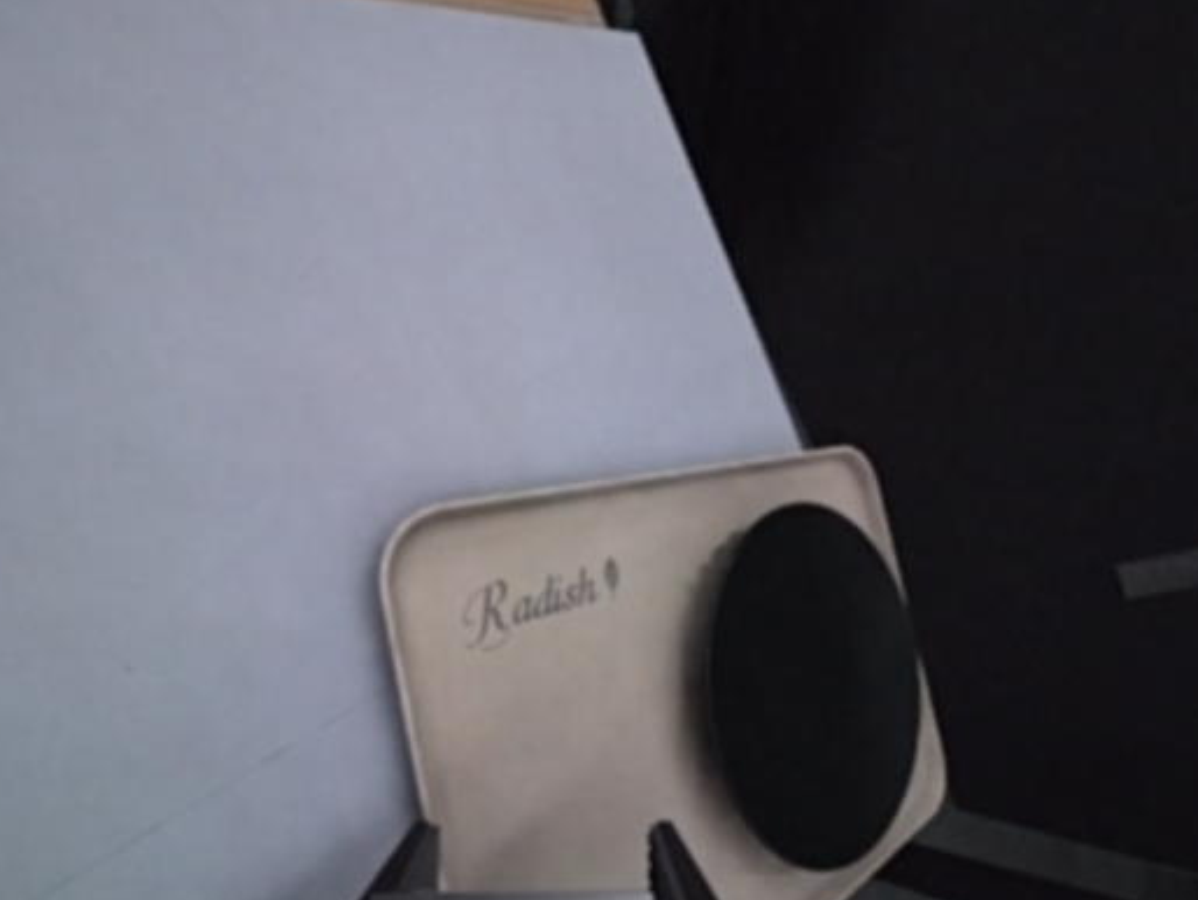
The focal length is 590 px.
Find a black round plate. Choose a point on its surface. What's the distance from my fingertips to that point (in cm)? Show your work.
Where the fingertips would meet: at (543, 850), depth ≈ 17.4 cm
Black round plate: at (798, 744), depth ≈ 34.9 cm
Forward = object depth - fingertip depth = 34.9 - 17.4 = 17.5 cm
Right of the fingertips ≈ 14.5 cm
Down from the fingertips ≈ 3.6 cm
Distance = √(forward² + right² + down²) = √(17.5² + 14.5² + 3.6²) = 23.0 cm
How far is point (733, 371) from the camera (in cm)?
39.5
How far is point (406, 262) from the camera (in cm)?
27.6
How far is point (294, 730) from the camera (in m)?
0.219
